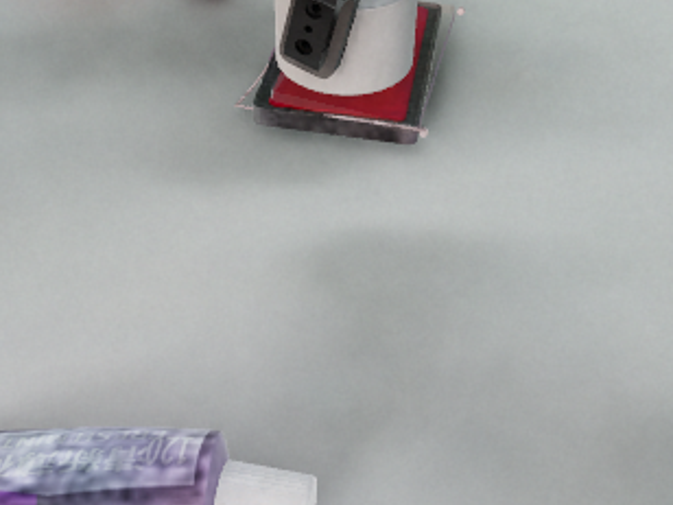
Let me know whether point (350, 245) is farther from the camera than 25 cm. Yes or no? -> yes
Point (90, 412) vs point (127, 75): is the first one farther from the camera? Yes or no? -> no
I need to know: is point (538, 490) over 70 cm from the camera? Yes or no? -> no
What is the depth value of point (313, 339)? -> 39.7 cm
